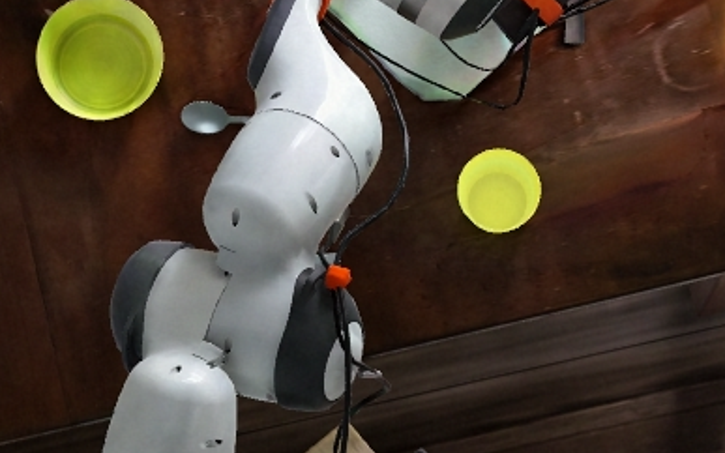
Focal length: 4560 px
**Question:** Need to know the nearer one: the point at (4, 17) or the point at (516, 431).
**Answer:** The nearer one is the point at (4, 17).

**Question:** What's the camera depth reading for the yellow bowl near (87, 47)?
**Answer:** Estimated at 4.30 m.

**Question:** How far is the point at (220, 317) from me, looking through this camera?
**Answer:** Roughly 3.76 m from the viewpoint.

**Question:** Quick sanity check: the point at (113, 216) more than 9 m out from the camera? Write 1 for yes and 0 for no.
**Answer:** 0

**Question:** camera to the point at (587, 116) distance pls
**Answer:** 4.29 m from the camera.

